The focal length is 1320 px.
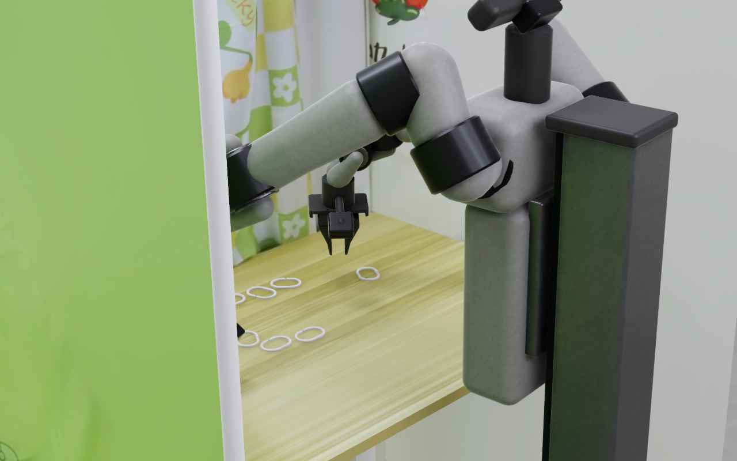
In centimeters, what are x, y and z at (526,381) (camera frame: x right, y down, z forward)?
(21.2, 20.3, 177.7)

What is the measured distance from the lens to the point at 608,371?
168.7 centimetres

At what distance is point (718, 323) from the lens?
2.19 meters

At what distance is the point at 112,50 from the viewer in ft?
4.46

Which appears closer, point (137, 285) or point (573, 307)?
point (137, 285)

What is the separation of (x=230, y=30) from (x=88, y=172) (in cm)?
84.0

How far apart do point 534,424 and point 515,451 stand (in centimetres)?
8.7

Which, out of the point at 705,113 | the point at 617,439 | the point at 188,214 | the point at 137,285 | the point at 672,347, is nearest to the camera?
the point at 188,214

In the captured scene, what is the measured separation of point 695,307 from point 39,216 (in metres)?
1.15

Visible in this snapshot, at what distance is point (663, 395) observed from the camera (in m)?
2.31

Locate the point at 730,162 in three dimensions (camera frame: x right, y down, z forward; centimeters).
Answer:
(57.0, -10.7, 208.4)

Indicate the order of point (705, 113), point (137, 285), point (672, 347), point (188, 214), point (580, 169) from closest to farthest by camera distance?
point (188, 214) < point (137, 285) < point (580, 169) < point (705, 113) < point (672, 347)

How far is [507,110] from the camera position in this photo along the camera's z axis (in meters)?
1.64

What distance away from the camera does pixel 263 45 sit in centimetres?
233.8

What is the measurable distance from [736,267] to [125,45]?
1181mm

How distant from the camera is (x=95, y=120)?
1.42 meters

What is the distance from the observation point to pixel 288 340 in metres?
2.14

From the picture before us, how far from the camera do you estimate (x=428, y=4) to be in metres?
2.44

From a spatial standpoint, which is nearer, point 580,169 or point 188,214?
point 188,214

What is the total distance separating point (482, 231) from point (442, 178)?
0.16 metres

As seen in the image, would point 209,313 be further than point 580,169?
No

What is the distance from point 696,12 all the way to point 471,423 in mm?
1003

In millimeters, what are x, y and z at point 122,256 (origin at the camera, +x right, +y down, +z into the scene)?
(-272, 29, 1462)
